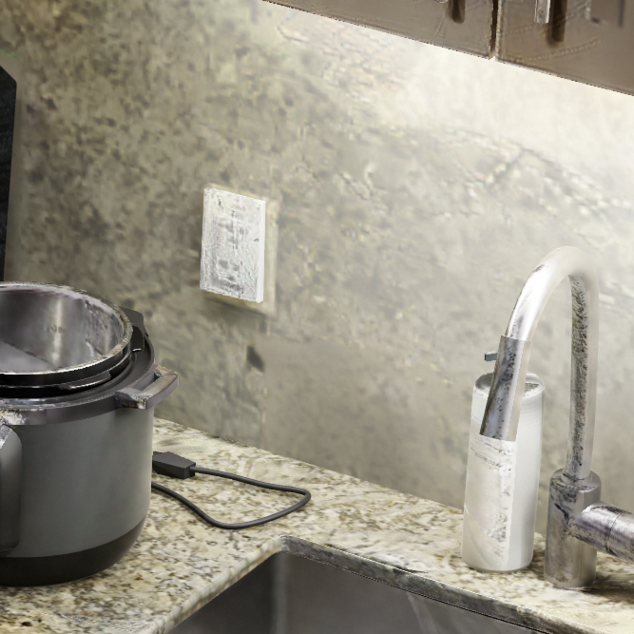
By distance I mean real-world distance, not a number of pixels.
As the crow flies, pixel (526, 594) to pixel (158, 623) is 0.3 m.
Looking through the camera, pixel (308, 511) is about 3.9 m away.
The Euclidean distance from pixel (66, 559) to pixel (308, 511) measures 0.3 m.
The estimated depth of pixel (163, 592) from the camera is 3.7 m.
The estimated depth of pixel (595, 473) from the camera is 3.8 m.
